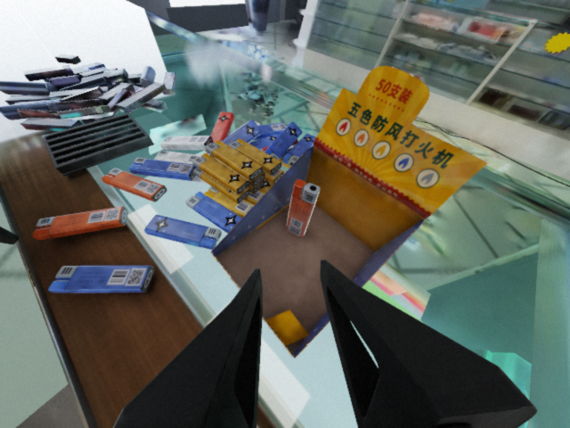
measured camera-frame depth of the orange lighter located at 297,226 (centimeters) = 22.3
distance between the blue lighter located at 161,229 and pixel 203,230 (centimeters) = 4.7
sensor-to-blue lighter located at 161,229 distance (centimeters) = 21.6
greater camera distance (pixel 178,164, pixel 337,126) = pixel 178,164
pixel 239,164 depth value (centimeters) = 23.6
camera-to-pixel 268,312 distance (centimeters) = 18.6
